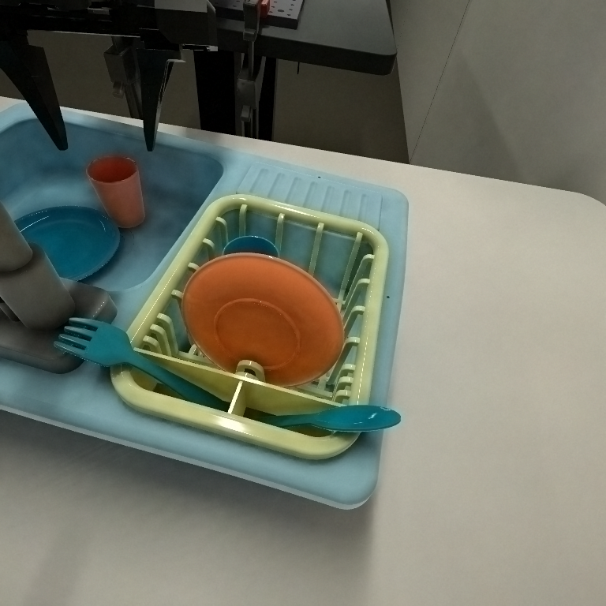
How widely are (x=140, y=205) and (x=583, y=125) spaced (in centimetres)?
72.1

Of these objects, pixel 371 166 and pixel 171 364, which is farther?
pixel 371 166

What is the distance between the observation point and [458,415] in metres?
0.315

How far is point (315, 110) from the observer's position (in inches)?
80.17

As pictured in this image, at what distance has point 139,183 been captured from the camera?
33.0 centimetres

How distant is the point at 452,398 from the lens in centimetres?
32.5

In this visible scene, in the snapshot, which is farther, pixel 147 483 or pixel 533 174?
pixel 533 174

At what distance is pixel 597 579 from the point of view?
253mm

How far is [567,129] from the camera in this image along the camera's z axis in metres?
0.672

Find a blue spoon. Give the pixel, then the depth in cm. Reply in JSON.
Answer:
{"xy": [366, 420], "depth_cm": 18.5}

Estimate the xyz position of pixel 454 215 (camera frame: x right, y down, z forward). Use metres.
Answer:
(0.199, -0.114, 0.488)

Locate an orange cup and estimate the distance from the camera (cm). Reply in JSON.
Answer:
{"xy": [121, 177], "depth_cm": 34.5}

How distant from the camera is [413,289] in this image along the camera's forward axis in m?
0.399

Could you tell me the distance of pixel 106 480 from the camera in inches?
10.08

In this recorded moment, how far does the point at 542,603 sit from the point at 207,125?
0.812 m

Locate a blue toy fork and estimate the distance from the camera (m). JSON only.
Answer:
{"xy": [106, 352], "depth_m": 0.190}

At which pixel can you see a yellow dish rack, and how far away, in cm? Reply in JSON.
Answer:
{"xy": [133, 390], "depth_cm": 18.8}

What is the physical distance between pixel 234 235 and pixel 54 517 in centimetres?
23.2

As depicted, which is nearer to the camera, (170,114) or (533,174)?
(533,174)

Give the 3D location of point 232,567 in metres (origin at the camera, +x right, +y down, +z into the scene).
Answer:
(-0.044, 0.167, 0.234)

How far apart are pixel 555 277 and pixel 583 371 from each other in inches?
4.99

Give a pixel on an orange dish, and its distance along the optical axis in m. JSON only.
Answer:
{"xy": [292, 349], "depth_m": 0.217}
